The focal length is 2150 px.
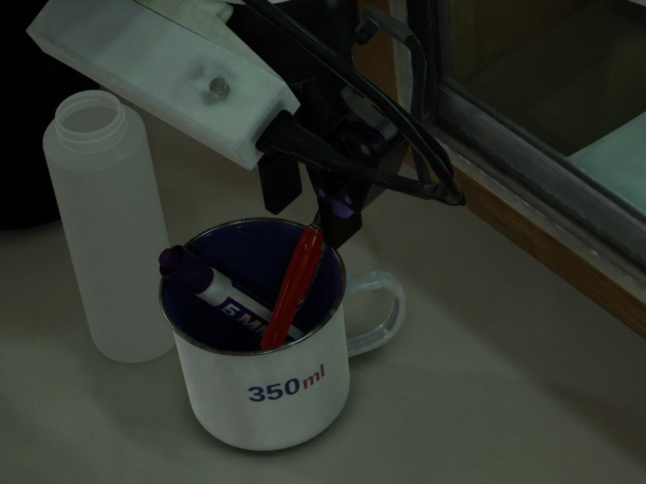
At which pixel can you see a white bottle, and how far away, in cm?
(125, 242), 112.3 cm

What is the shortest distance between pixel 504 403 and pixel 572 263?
0.10 metres

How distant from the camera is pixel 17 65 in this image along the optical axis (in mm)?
1275

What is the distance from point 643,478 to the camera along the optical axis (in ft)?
3.63

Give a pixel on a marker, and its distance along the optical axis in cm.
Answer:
[243,302], 112.5 cm

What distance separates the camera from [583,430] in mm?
1130

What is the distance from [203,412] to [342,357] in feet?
0.26

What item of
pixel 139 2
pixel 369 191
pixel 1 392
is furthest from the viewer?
pixel 1 392

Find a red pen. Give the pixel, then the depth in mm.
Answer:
[303, 270], 1114 mm

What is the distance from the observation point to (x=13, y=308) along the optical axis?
1.23m

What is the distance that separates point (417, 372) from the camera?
116.9 centimetres

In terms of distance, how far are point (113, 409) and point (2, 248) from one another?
15.0 cm

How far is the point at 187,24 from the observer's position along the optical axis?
0.94 metres

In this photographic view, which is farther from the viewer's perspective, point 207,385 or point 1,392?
point 1,392

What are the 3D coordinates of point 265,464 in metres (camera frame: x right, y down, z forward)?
(-0.030, 0.118, 1.135)

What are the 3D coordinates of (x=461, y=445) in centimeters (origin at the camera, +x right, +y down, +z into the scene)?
(7.3, 10.7, 113.1)

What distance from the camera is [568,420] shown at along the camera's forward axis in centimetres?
113.6

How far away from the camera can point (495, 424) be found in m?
1.14

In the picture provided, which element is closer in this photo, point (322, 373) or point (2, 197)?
point (322, 373)

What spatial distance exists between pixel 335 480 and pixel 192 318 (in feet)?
0.39
